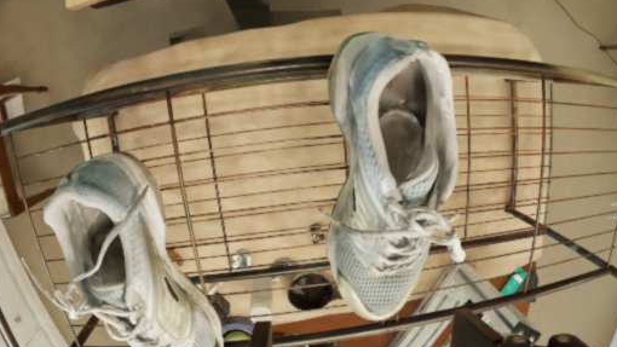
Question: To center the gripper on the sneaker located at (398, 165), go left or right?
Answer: Aligning the TCP with the sneaker located at (398, 165) requires a shift to the right.

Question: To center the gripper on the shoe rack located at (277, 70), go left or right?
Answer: Aligning the TCP with the shoe rack located at (277, 70) requires a shift to the left.

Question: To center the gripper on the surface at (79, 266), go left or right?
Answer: Aligning the TCP with the surface at (79, 266) requires a shift to the left.

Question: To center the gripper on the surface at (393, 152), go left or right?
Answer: Aligning the TCP with the surface at (393, 152) requires a shift to the right.

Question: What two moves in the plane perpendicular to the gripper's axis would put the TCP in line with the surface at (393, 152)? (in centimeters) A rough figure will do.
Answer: To line the gripper up with the surface at (393, 152) in its own frame, it should move 5 cm right and 9 cm up.

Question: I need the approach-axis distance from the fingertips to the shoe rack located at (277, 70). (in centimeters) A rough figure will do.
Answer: Ignoring sideways offset, the shoe rack located at (277, 70) is ahead of the fingertips along the gripper's axis by 14 cm.

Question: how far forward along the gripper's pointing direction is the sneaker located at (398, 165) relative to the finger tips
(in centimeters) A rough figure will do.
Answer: The forward offset of the sneaker located at (398, 165) from the gripper's fingertips along the tool axis is 14 cm.

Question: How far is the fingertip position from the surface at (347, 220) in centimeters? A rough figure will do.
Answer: Distance from the claw tips to the surface at (347, 220) is estimated at 13 cm.

